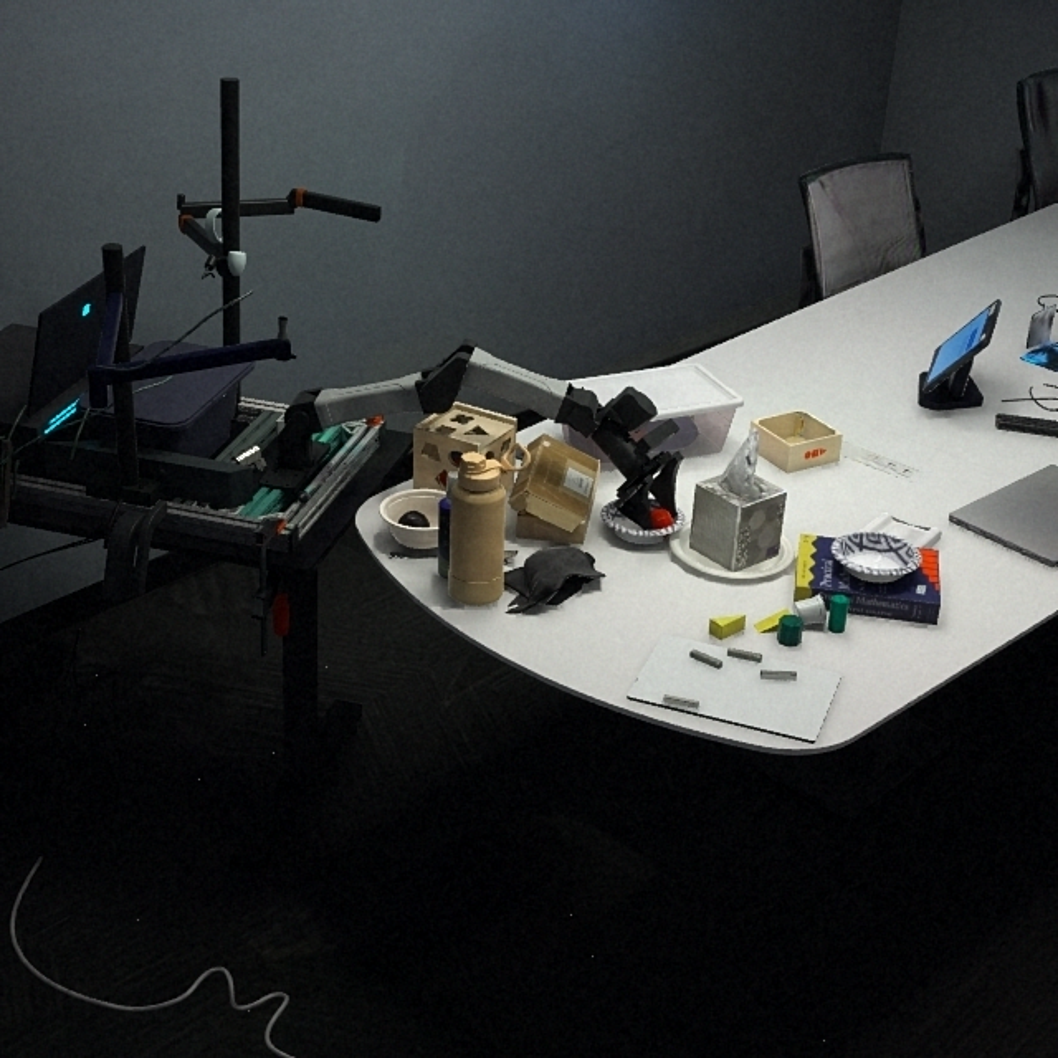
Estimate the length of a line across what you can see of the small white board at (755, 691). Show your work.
True size ≈ 29.2 cm
Opposite edges: (645, 665), (827, 709)
Size in pixels = √((827 - 645)² + (709 - 665)²) = 187 px
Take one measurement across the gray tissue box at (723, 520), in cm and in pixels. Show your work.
True size ≈ 15.6 cm
Opposite edges: (692, 517), (781, 527)
Size in pixels = √((781 - 692)² + (527 - 517)²) = 90 px
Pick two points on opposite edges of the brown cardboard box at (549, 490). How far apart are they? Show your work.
True size ≈ 14.5 cm
Opposite edges: (515, 482), (593, 501)
Size in pixels = √((593 - 515)² + (501 - 482)²) = 80 px
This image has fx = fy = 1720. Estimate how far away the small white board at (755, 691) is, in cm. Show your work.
Depth = focal length × true size / size in pixels = 1720 × 29.2 / 187 = 268.6 cm
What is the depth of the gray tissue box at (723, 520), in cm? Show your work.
Depth = focal length × true size / size in pixels = 1720 × 15.6 / 90 = 298.1 cm
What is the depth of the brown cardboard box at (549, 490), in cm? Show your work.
Depth = focal length × true size / size in pixels = 1720 × 14.5 / 80 = 311.8 cm
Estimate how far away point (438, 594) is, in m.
2.897
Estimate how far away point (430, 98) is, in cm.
444.2
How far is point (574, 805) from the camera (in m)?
3.605
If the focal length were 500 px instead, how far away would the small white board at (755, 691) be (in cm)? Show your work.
Depth = focal length × true size / size in pixels = 500 × 29.2 / 187 = 78.1 cm
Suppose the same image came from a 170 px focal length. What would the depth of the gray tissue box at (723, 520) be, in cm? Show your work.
Depth = focal length × true size / size in pixels = 170 × 15.6 / 90 = 29.5 cm
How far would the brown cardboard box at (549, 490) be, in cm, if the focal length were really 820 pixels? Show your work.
Depth = focal length × true size / size in pixels = 820 × 14.5 / 80 = 148.6 cm
